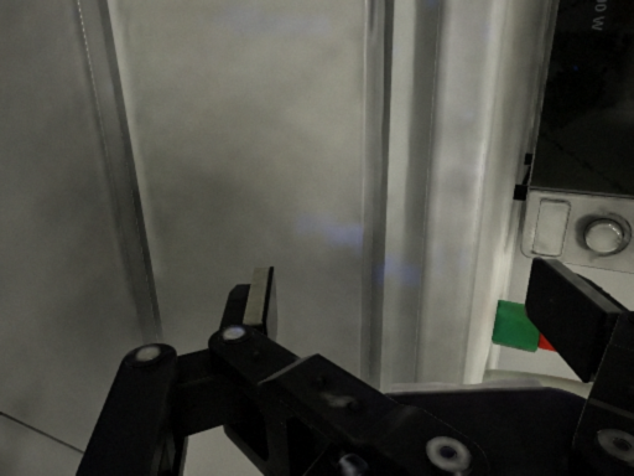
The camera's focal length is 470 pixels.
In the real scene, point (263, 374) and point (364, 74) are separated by 188 millimeters, point to point.
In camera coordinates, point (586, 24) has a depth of 403 millimeters.
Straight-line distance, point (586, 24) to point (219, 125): 334 millimeters.
